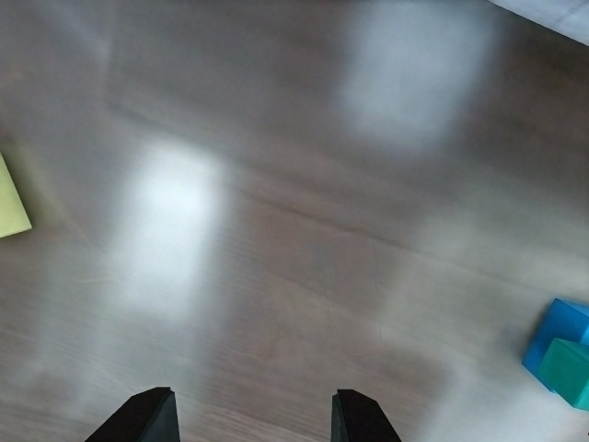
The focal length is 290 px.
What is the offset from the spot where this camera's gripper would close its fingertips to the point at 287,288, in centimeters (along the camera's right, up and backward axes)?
(0.8, 1.0, -12.2)

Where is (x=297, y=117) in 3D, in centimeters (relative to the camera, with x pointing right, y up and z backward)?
(0.2, 6.8, -18.8)

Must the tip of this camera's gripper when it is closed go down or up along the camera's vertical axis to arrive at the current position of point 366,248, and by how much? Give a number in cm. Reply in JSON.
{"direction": "up", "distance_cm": 4.2}

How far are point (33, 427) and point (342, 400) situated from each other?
0.317 m

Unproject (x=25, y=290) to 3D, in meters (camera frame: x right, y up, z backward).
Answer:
(-0.205, -0.053, -0.219)

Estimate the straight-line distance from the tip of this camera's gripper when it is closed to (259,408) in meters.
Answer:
0.177

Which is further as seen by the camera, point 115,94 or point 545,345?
point 545,345

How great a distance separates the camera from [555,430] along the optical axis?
0.801ft

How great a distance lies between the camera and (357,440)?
7.3 centimetres

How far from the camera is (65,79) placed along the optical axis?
184mm

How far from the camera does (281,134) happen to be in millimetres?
190

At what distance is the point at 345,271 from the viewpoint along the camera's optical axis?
0.212 metres

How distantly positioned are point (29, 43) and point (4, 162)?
79mm

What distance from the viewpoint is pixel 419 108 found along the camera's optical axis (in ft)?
0.608

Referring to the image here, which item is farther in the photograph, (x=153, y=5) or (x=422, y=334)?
(x=422, y=334)

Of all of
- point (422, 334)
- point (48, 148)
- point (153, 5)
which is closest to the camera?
point (153, 5)

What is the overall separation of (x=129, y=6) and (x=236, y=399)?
29.1cm

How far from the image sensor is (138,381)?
0.237 meters

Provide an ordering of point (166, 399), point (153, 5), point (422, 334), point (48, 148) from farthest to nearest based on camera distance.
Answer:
point (422, 334) → point (48, 148) → point (153, 5) → point (166, 399)

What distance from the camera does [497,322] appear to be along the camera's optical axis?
221mm

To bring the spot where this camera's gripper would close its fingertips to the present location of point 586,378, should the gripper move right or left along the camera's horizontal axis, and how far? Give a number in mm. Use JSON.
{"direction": "right", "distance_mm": 182}

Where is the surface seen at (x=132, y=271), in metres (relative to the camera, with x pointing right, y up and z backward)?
(-0.121, -0.037, -0.214)

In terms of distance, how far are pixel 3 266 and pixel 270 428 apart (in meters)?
0.246

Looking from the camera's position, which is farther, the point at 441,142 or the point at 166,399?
the point at 441,142

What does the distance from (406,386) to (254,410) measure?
0.420 feet

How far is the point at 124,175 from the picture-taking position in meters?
0.198

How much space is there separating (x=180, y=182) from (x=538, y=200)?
0.248 meters
